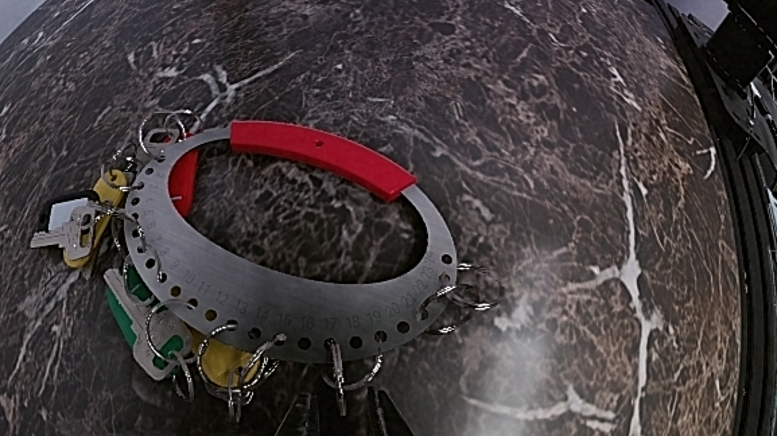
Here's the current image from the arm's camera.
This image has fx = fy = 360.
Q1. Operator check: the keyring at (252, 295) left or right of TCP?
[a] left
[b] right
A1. [a] left

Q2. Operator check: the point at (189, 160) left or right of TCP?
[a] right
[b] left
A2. [b] left

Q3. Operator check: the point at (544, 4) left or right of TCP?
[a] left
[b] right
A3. [b] right

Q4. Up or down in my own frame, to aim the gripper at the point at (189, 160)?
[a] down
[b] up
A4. [b] up

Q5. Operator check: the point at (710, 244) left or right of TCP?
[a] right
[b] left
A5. [a] right

